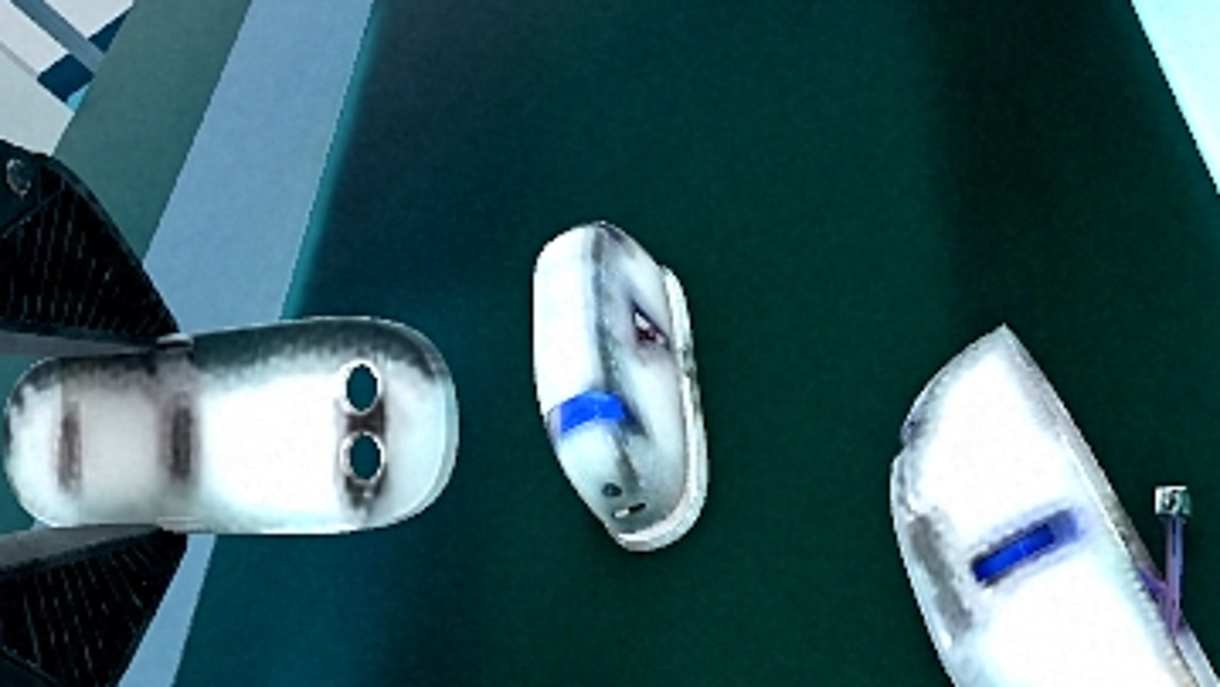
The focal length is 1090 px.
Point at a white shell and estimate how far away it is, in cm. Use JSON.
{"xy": [630, 447], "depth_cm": 26.0}
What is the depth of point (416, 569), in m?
0.324
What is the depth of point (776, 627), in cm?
24.4
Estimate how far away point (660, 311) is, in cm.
30.5
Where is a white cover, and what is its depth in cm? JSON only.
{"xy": [192, 440], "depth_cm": 17.5}
